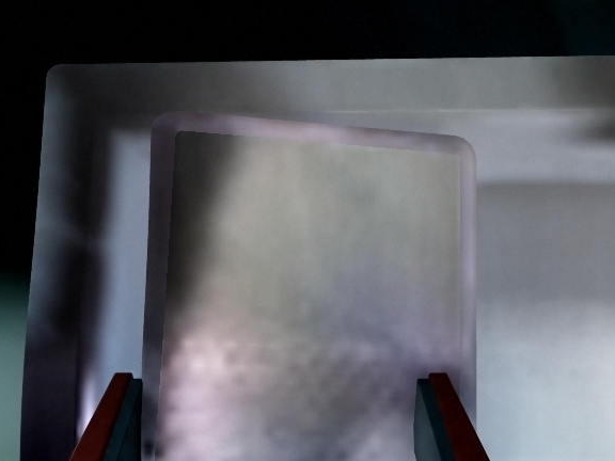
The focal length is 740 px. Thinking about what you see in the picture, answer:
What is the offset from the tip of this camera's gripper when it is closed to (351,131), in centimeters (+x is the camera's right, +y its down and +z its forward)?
(1.8, -6.7, 0.5)

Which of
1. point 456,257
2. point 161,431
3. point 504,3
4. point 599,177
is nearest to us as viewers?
point 161,431

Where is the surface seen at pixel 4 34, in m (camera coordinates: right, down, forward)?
(-0.133, -0.086, 0.321)

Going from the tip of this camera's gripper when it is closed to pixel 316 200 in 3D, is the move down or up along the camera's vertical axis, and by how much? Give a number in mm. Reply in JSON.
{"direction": "up", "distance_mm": 49}

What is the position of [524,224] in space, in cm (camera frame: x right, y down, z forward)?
(8.1, -0.2, 27.9)

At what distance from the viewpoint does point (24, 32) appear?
1.053 ft

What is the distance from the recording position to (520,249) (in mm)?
278

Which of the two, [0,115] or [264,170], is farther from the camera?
[0,115]

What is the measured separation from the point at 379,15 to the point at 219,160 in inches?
6.20

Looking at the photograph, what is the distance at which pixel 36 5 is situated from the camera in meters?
0.322

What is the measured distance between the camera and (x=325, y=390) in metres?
0.180

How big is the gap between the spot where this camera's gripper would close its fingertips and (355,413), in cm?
2.0

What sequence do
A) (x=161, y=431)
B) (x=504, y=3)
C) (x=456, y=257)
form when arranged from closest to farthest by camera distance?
(x=161, y=431)
(x=456, y=257)
(x=504, y=3)

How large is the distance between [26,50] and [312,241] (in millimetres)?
200

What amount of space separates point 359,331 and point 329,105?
0.195ft

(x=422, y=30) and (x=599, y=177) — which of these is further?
(x=422, y=30)

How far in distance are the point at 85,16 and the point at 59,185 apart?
15.1cm

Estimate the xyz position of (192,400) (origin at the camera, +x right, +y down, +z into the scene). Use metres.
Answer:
(-0.027, 0.040, 0.174)

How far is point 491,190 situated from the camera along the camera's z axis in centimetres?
28.2

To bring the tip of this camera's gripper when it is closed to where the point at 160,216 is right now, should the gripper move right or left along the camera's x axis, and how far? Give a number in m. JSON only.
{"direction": "left", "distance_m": 0.029}

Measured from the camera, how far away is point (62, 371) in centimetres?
18.9

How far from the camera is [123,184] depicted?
0.735ft

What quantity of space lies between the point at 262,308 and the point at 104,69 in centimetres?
8.0

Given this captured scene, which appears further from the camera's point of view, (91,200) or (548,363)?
(548,363)

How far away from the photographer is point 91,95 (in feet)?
0.655

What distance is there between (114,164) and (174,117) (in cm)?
4.1

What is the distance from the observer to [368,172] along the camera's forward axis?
7.49 inches
